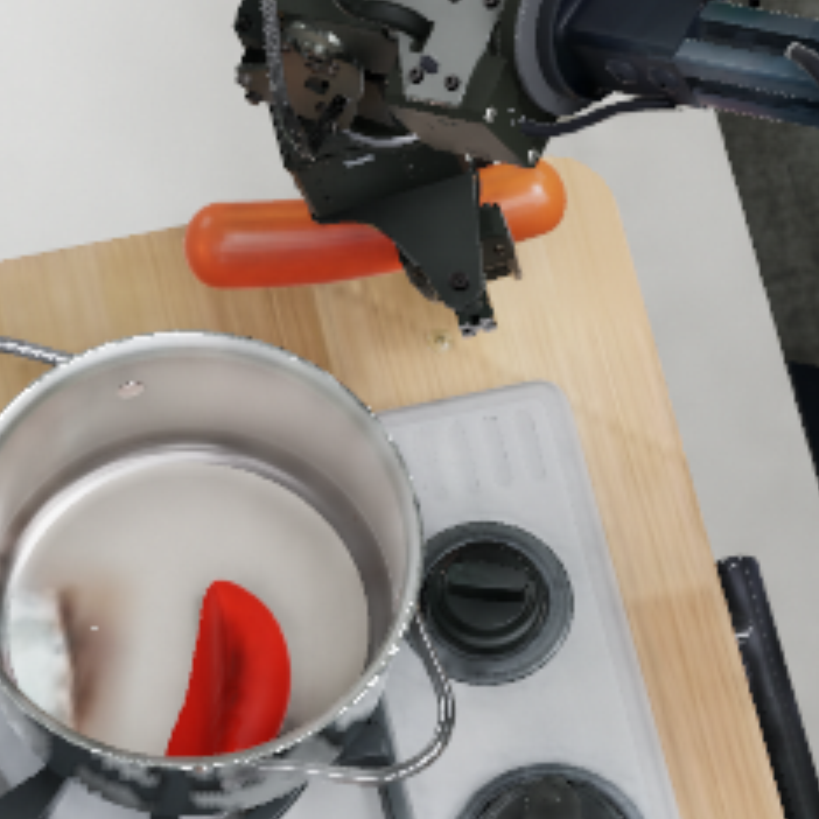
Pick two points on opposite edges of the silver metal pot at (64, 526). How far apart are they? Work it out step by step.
Physical size ≈ 13.3 cm
Edge pixels: (147, 332), (232, 811)
Apparent size = √((232 − 147)² + (811 − 332)²) = 486 px
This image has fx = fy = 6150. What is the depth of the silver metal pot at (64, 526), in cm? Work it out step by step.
Distance = focal length × physical size / apparent size = 6150 × 13.3 / 486 = 168.3 cm
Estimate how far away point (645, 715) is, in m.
1.738
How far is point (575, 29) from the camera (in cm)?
154.8
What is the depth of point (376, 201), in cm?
170.6
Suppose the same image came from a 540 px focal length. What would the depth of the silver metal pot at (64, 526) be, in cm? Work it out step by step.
Distance = focal length × physical size / apparent size = 540 × 13.3 / 486 = 14.8 cm
